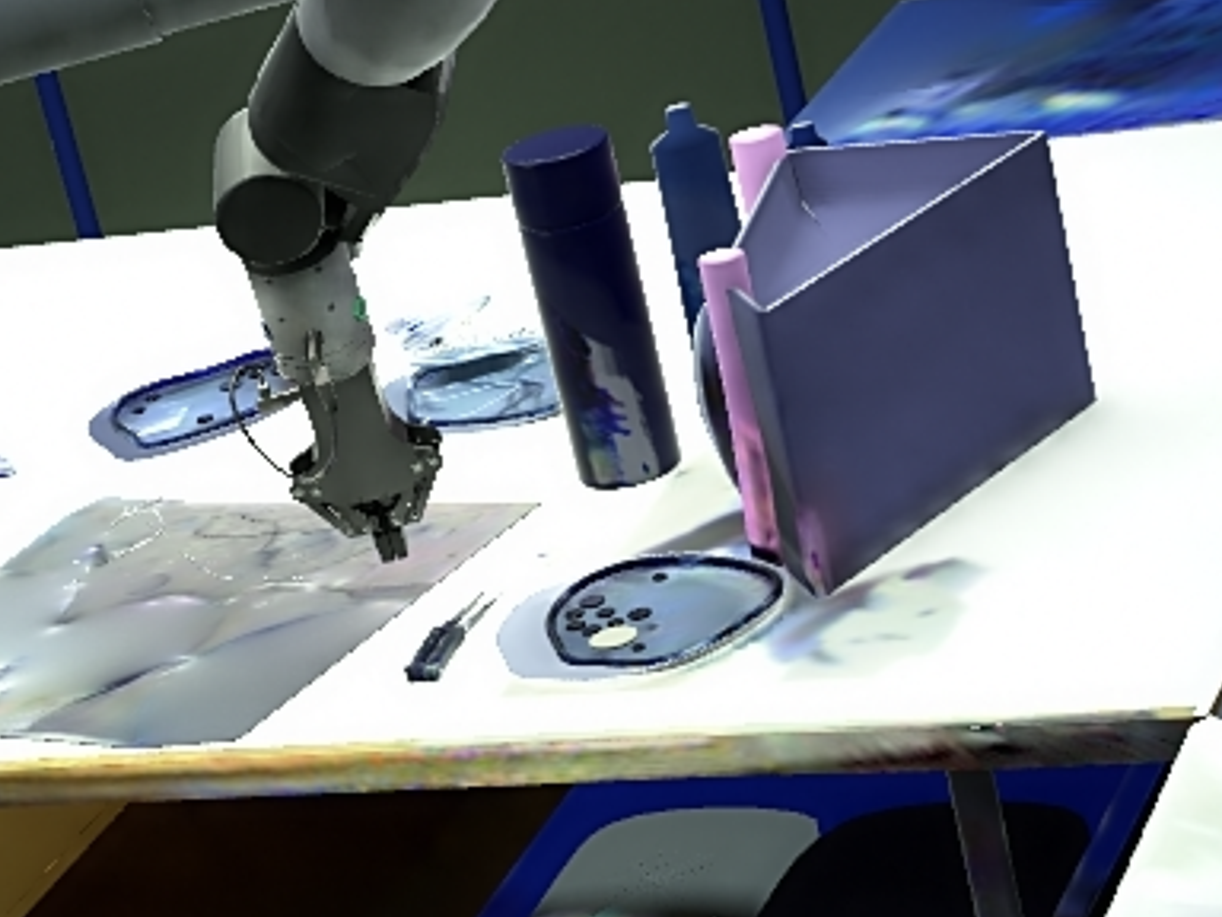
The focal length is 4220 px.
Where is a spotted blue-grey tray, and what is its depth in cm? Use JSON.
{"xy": [688, 606], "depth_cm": 239.5}
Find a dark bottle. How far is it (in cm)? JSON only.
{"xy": [583, 272], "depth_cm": 253.8}
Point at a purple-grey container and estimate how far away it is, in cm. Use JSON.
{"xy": [848, 326], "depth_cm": 235.2}
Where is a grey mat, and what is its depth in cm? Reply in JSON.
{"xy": [167, 616], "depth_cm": 258.6}
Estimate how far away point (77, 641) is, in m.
2.584
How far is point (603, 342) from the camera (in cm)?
255.5
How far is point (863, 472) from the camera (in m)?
2.376
